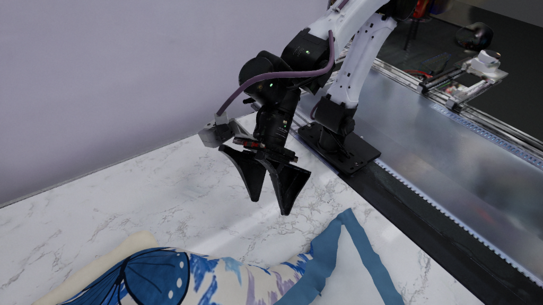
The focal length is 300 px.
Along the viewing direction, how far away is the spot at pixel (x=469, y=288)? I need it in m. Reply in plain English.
Seen from the camera, the spot at pixel (x=469, y=288) lies at a depth of 0.551 m.
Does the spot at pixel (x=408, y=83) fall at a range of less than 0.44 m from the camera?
No.
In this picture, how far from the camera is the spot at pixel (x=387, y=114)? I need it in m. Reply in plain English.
The depth of the spot at pixel (x=387, y=114) is 0.937 m.
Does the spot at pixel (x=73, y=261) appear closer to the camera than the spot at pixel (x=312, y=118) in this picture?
Yes.
